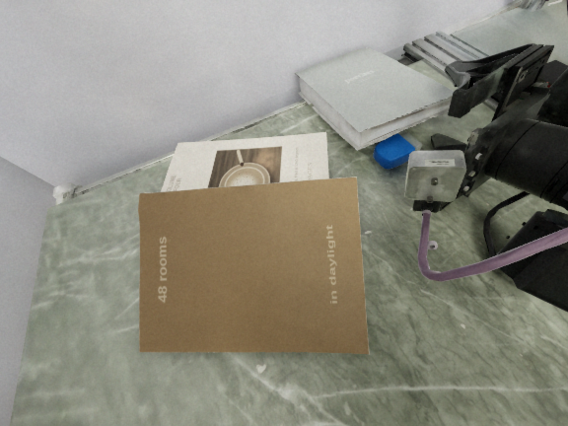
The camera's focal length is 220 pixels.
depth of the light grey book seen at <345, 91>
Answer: 0.34 m
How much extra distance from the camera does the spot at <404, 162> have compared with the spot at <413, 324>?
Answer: 0.09 m
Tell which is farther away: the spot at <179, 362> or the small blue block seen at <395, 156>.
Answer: the small blue block seen at <395, 156>
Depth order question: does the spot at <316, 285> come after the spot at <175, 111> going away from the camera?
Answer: no
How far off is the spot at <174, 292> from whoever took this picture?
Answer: 0.22 m
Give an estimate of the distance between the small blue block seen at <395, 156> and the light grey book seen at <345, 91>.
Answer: 0.13 m
